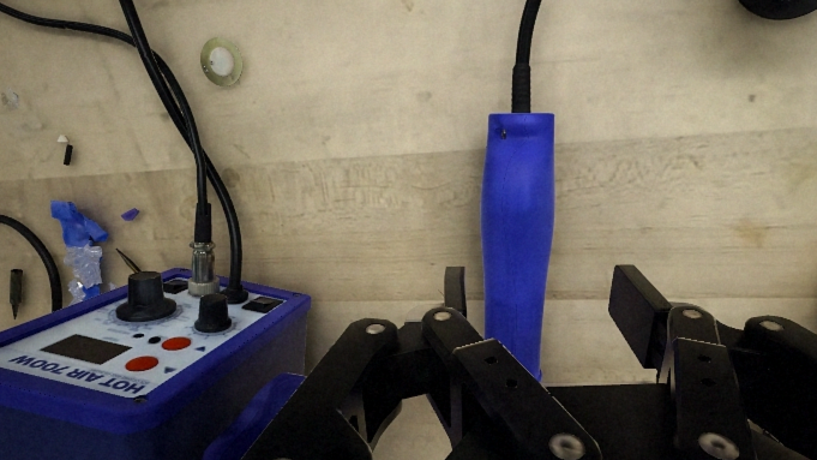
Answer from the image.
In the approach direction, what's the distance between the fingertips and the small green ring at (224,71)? 127 mm
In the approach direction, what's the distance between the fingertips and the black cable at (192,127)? 107 mm
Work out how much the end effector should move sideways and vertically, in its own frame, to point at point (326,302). left: 120 mm, down: 63 mm
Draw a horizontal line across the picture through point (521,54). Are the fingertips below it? yes
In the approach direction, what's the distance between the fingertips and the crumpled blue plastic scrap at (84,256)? 126 mm
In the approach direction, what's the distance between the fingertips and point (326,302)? 105 mm
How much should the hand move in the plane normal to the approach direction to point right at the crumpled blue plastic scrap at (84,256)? left: 292 mm, down: 38 mm
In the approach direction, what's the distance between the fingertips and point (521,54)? 59 mm
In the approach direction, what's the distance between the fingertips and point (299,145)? 118 mm
